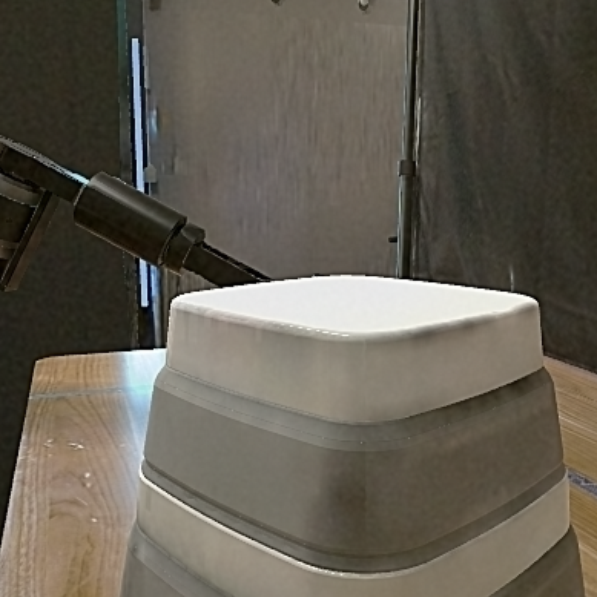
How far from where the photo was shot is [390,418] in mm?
255

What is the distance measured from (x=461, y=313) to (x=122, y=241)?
55.2 centimetres

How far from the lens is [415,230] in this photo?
136.8cm

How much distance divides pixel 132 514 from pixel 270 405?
0.336 meters

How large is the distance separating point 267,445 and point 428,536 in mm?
68

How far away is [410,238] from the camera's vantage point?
1348 millimetres

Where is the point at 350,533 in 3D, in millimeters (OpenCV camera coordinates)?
(19, 82, 250)

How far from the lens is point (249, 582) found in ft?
0.901

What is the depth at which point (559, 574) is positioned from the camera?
31.4 cm

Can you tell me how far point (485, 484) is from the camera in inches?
11.00

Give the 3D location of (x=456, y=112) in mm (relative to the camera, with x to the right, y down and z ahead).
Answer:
(281, -330, 1254)

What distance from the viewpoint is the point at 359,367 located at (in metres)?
0.253

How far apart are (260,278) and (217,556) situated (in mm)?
532

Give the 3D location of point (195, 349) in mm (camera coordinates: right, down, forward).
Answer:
(-44, 22, 312)

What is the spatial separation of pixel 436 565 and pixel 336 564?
0.123 ft

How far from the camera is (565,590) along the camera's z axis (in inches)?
12.47

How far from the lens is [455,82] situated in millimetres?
1256
